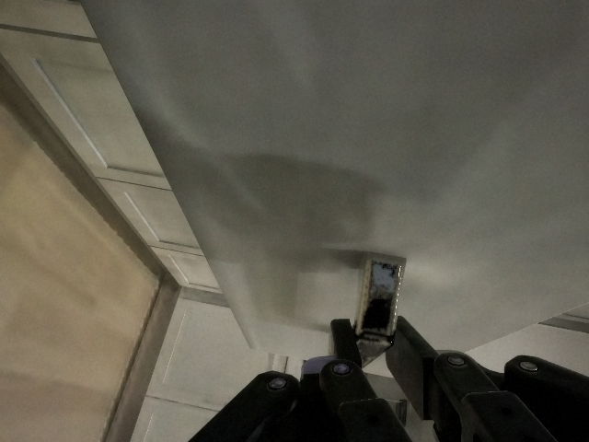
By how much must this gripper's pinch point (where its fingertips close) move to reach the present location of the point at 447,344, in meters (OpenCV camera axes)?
(0.066, 0.029, 0.087)

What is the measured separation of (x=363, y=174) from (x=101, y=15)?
6.9 cm

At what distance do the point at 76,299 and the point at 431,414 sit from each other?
145.0cm

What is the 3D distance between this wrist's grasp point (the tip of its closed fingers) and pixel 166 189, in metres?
0.986

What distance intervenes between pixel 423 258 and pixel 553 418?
0.060 m

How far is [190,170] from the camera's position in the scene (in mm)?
123

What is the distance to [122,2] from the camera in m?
0.074

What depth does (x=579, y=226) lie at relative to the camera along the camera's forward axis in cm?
10.9

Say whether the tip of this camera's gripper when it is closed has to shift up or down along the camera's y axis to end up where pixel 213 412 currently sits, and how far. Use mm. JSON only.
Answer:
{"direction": "down", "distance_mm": 769}

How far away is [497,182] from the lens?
0.326 ft

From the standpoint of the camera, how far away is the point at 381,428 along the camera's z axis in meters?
0.084

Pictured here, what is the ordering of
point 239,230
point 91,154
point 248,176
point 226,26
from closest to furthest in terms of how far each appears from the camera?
point 226,26 → point 248,176 → point 239,230 → point 91,154

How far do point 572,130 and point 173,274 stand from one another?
1.813 metres

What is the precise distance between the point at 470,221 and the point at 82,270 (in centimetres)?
144.8

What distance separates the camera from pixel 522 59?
69 millimetres

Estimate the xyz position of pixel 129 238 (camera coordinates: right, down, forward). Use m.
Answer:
(-0.673, 0.069, 1.624)

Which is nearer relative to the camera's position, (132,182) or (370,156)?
(370,156)

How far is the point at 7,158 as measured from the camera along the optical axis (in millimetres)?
952

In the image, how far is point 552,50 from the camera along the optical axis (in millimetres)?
66

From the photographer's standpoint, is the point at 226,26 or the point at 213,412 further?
the point at 213,412

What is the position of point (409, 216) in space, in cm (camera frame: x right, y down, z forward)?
(3.5, -0.1, 12.2)

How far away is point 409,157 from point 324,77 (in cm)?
3.1

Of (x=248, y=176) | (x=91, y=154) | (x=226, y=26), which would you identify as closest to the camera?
(x=226, y=26)

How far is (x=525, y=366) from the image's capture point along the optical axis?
11.3 cm

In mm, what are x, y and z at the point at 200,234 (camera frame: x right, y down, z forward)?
(-40, 6, 167)

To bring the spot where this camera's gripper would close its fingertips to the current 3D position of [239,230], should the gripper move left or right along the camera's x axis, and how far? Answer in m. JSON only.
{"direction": "left", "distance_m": 0.051}

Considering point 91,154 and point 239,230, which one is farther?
point 91,154
